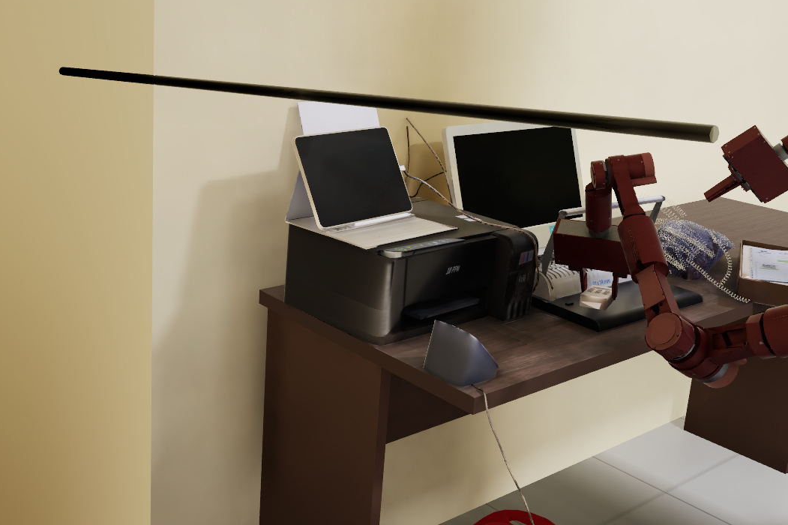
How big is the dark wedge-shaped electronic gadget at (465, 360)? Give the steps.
Physical size ~ 12.3 cm
Endpoints: (429, 342), (494, 375)
Size in pixels = sqrt((494 - 429)**2 + (375 - 342)**2) = 73 px
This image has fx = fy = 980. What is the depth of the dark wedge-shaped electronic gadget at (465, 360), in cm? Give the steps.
Depth = focal length * physical size / size in pixels = 980 * 12.3 / 73 = 165.1 cm
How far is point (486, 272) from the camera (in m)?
1.91
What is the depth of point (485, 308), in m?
1.94
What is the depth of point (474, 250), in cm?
187.0
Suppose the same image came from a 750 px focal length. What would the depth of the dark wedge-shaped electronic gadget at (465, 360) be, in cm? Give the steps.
Depth = focal length * physical size / size in pixels = 750 * 12.3 / 73 = 126.4 cm
